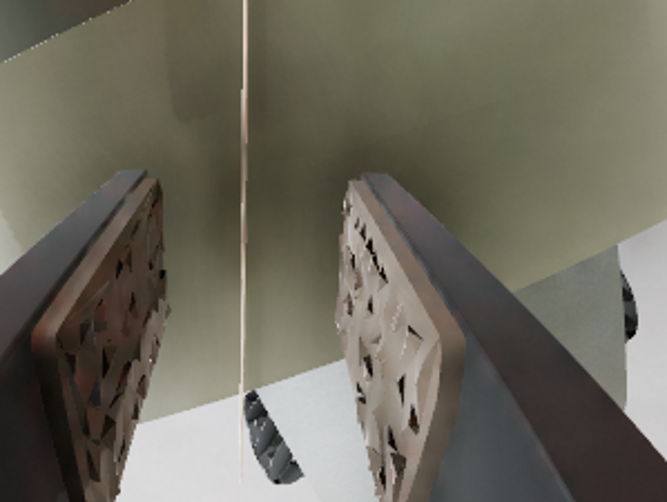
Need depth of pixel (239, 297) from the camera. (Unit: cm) Depth: 9.3 cm.
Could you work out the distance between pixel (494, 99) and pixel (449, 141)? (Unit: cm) Somewhere around 1.1 cm.
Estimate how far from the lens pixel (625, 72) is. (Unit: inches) Roughly 3.4 in.
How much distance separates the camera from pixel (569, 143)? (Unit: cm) 9.0 cm.
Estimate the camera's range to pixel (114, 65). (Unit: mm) Roughly 75 mm.
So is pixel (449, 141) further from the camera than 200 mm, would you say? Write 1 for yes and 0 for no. 0
